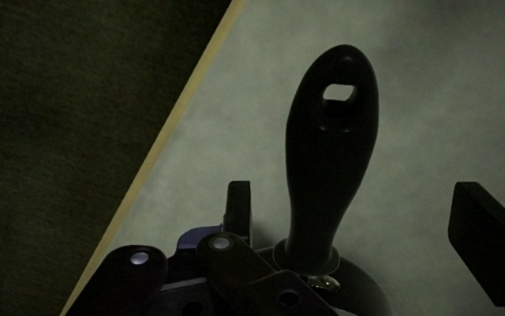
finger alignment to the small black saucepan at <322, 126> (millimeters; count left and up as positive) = [6, 18]
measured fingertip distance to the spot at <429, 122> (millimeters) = 152
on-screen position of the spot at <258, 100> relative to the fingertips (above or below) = above
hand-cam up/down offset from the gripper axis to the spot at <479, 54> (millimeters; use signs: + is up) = 28
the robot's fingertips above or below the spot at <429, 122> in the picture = below
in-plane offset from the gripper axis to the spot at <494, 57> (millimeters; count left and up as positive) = [-103, 26]
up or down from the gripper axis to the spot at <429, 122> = down
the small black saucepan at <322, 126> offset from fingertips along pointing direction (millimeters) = 25
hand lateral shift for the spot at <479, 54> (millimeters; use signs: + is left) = -94
